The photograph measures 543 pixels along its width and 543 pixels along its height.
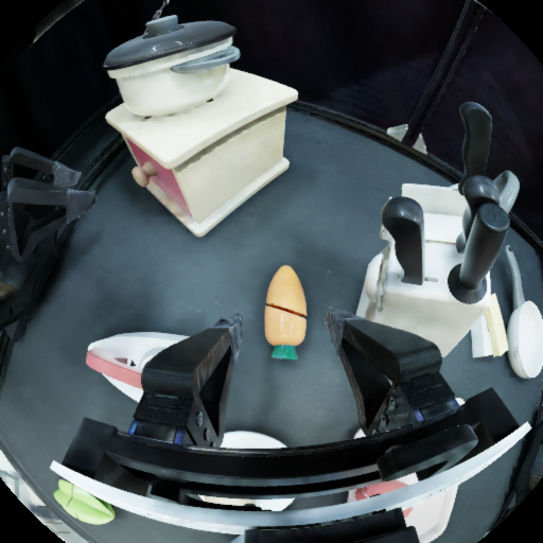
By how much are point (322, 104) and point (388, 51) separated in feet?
0.499

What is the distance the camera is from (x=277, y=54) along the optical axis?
257 mm

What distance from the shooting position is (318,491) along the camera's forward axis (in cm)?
5.3

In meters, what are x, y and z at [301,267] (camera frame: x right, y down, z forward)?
(0.030, -0.004, 0.233)

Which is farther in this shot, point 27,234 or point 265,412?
point 265,412

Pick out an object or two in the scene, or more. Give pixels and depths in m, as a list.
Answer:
- orange carrot (285, 321): 0.177 m
- white pot (199, 69): 0.117 m
- frying pan (524, 314): 0.215 m
- toy box (208, 154): 0.174 m
- toy knife (402, 222): 0.077 m

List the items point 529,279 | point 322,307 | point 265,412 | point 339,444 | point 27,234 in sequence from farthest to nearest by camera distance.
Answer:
point 529,279 → point 322,307 → point 265,412 → point 27,234 → point 339,444

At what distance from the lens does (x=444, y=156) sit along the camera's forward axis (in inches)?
11.55

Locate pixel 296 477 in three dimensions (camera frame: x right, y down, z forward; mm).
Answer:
(6, 52, 43)

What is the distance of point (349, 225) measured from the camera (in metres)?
0.255

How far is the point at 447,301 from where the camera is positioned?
0.099 meters

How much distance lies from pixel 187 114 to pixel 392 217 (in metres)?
0.181

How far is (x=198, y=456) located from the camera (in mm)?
48

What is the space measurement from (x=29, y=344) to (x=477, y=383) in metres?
0.578

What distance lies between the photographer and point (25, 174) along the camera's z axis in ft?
0.802

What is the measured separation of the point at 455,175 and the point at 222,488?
1.539 feet

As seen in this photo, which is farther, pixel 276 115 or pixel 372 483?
pixel 276 115

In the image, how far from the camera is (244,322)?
211 mm
